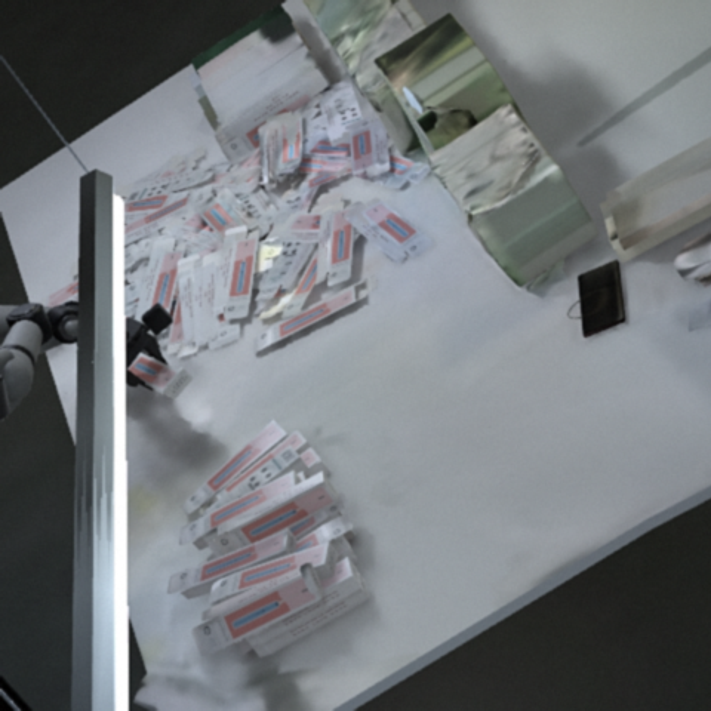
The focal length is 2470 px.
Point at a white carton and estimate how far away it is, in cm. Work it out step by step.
Location: (234, 101)
Edges: (213, 108), (310, 53)
Apparent span = √((310 - 213)² + (108 - 53)²) = 112 px
Physical span ≈ 22.8 cm
Distance = focal length · physical span / apparent span = 2470 · 22.8 / 112 = 502.8 cm
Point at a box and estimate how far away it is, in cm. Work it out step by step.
Location: (230, 618)
Edges: (194, 639), (318, 578)
Apparent span = √((318 - 194)² + (639 - 578)²) = 138 px
Physical span ≈ 21.5 cm
Distance = focal length · physical span / apparent span = 2470 · 21.5 / 138 = 384.8 cm
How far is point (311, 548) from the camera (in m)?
3.698
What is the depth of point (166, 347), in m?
4.532
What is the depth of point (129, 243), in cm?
485.2
